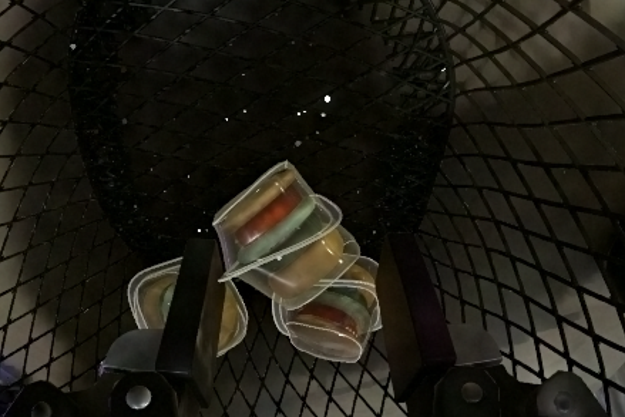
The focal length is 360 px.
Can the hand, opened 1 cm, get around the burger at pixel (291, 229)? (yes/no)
no
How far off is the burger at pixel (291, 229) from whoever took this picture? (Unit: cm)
The burger at pixel (291, 229) lies at roughly 8.3 cm from the camera.
